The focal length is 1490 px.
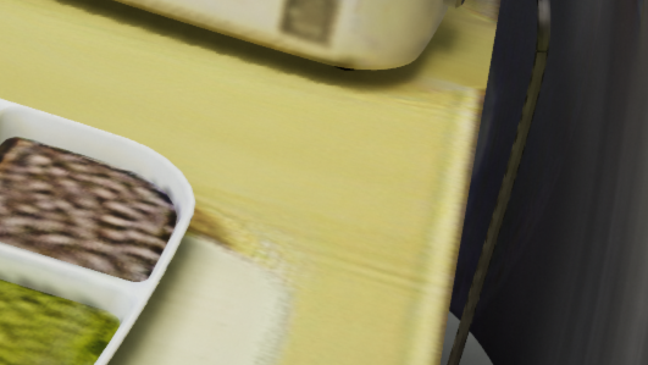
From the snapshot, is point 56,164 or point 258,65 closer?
point 56,164

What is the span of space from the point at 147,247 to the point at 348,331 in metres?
0.07

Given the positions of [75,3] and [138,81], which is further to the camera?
[75,3]

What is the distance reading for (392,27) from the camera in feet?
1.90

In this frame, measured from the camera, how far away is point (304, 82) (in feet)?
1.93

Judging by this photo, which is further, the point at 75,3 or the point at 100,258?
the point at 75,3

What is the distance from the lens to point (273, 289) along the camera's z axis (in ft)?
1.52

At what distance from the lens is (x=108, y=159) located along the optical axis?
1.596 ft

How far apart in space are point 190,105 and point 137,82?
2.4cm

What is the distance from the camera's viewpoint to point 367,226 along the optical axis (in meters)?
0.51

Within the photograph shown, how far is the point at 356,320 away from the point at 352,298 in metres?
0.01

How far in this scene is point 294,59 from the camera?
605 mm

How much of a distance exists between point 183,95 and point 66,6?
0.08 meters

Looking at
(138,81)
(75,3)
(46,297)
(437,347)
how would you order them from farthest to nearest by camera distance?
(75,3) > (138,81) > (437,347) > (46,297)

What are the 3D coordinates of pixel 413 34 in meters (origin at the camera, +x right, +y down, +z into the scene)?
(0.035, -0.058, 0.589)

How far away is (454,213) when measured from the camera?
0.53 m

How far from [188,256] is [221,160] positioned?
0.209 feet

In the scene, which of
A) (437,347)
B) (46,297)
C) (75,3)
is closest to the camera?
(46,297)

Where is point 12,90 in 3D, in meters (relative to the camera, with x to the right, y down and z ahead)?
(-0.111, -0.033, 0.535)

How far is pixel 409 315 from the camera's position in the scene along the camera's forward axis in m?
0.47

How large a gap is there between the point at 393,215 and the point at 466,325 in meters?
0.31

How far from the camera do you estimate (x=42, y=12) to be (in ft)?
1.95

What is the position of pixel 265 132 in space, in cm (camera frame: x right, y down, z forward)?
(-2.2, -1.8, 54.8)
